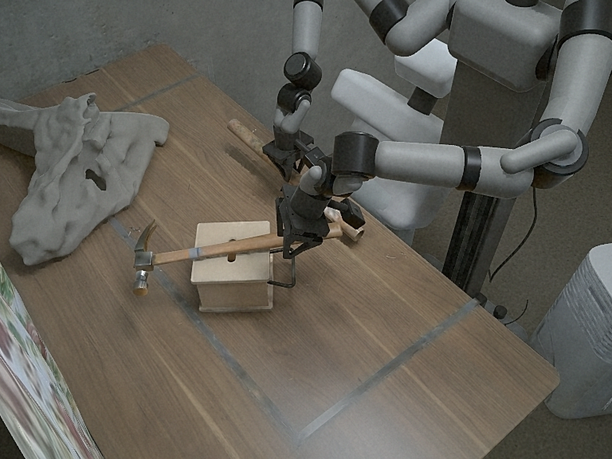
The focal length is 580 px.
Question: how much further back is the mottled brown cylinder near [242, 131] compared to the wooden box near [241, 292]
(Unit: meters) Answer in JSON.
Answer: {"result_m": 0.26}

Question: Which of these is closer to the viewer: the hammer near [268, 241] or the crumpled grey cloth near [118, 147]? Answer in JSON.
Answer: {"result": "hammer"}

Question: Could you estimate how far point [45, 190] is from the camera in meters? Answer in JSON.
Answer: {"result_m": 1.20}

Question: Compute the depth of point [144, 202] in camera coordinates. (Unit: meters) Answer in JSON.
Answer: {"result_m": 1.38}

Question: Camera distance of point [112, 56] in meters? Answer in JSON.
Answer: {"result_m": 1.75}

Question: What is the depth value of point [101, 95] in meters? Answer in JSON.
Answer: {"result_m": 1.65}

Question: The crumpled grey cloth near [118, 147] is how far from the hammer near [268, 241] in meters? Answer in JSON.
Answer: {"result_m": 0.50}

Question: need distance point [246, 123] to the mottled brown cylinder near [242, 131]
(Unit: meters) Answer in JSON.
Answer: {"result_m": 0.18}

